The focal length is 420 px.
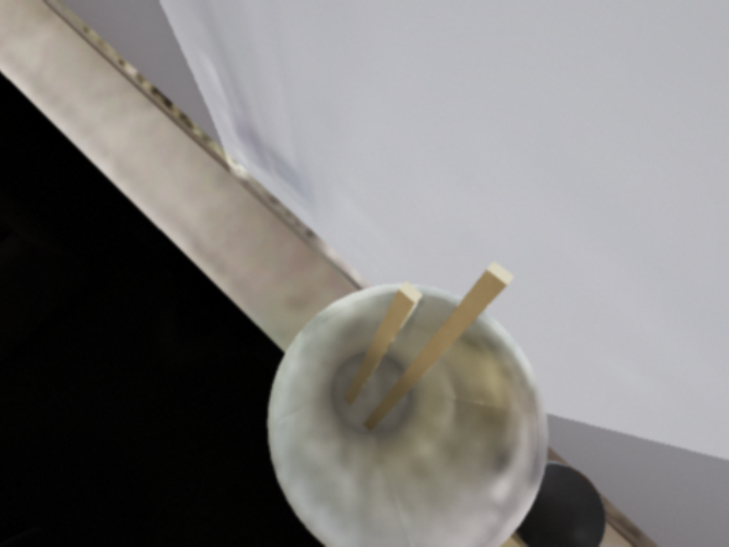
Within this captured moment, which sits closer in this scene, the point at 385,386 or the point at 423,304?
the point at 423,304

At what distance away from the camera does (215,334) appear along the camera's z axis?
114.9 cm

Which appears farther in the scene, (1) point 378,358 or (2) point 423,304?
(1) point 378,358

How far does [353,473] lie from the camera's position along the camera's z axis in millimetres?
195

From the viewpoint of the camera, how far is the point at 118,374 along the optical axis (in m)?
1.11

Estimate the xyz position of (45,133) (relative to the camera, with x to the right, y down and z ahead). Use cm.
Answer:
(-98.7, -43.4, 126.5)

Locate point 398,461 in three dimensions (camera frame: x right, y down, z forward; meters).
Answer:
(0.018, 0.099, 0.222)

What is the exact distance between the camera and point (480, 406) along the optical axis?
0.591 ft

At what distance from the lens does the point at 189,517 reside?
1.03 meters

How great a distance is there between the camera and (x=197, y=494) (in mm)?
1049

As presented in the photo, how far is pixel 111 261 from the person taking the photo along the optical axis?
117.9 cm

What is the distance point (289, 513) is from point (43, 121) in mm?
1369

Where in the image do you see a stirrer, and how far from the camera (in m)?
(483, 293), 0.127 m

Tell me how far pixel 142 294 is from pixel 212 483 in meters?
0.54

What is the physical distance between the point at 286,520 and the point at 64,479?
56.3 cm

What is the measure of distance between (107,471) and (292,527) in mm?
487

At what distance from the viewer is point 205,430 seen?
1087mm
